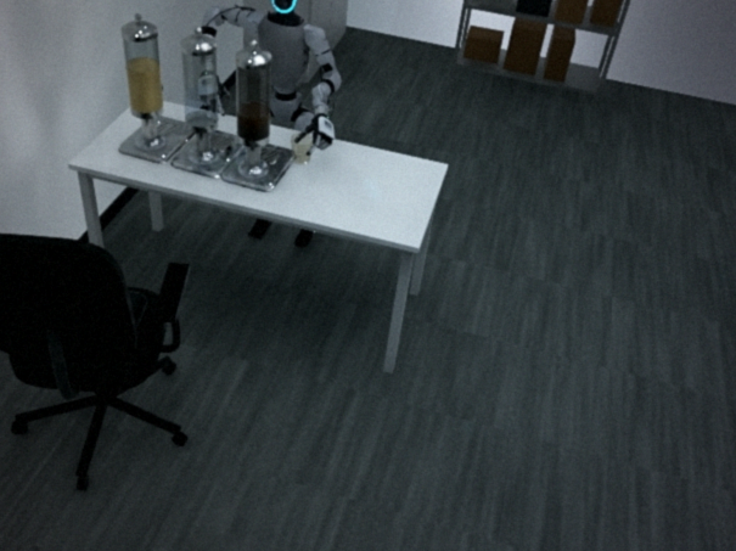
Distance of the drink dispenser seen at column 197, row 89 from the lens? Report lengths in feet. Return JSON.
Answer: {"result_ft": 9.2}
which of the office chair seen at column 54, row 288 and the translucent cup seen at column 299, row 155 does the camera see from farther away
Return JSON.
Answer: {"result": "translucent cup"}
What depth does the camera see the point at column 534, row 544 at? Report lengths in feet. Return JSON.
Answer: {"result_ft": 9.0}
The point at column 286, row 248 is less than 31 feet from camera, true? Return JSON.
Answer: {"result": true}
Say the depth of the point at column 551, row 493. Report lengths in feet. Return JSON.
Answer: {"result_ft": 9.5}
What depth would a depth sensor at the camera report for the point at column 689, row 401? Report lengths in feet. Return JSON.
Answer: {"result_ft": 10.9}
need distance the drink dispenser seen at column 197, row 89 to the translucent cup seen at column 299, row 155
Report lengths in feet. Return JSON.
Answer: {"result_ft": 1.5}
